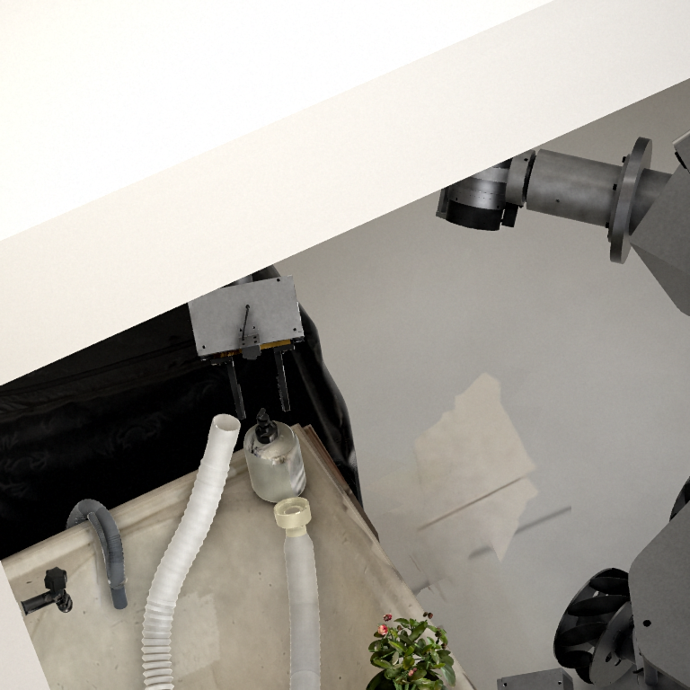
The dark grey drain hose at column 117, row 577 or the spot at pixel column 558, row 661, which one's closer? Return JSON.
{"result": "dark grey drain hose at column 117, row 577"}
how far away is the white flexible drain hose at column 180, row 544 from the camera in this shot
In feet, please. Return JSON.
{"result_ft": 12}
Is the soap bottle at column 277, row 463 less than 26 feet from the camera? Return JSON.
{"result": true}
